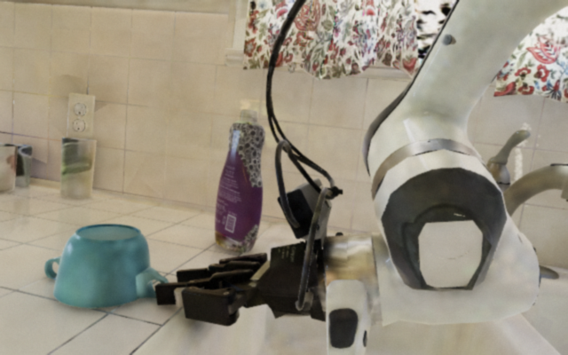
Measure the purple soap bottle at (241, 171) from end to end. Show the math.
True span ≈ 22.9 cm
Endpoints: (234, 251), (248, 110)
Span in the image = √((248 - 234)² + (251 - 110)²) = 142 px
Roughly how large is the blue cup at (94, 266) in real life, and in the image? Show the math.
True span ≈ 12.1 cm
Endpoints: (48, 277), (149, 255)
Span in the image = √((149 - 48)² + (277 - 255)²) = 103 px
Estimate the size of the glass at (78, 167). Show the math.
True span ≈ 13.6 cm
Endpoints: (77, 197), (79, 138)
Span in the image = √((79 - 77)² + (197 - 138)²) = 59 px
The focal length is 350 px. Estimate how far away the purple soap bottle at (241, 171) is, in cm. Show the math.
Distance = focal length · true span / span in the image = 350 · 22.9 / 142 = 56.4 cm
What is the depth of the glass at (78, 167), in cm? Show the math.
Distance = focal length · true span / span in the image = 350 · 13.6 / 59 = 80.7 cm
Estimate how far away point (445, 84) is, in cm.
31.4
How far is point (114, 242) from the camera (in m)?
0.361
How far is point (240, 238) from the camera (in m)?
0.559
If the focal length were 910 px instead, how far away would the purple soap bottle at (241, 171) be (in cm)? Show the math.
Distance = focal length · true span / span in the image = 910 · 22.9 / 142 = 146.8 cm
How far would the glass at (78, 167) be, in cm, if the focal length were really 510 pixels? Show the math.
Distance = focal length · true span / span in the image = 510 · 13.6 / 59 = 117.6 cm
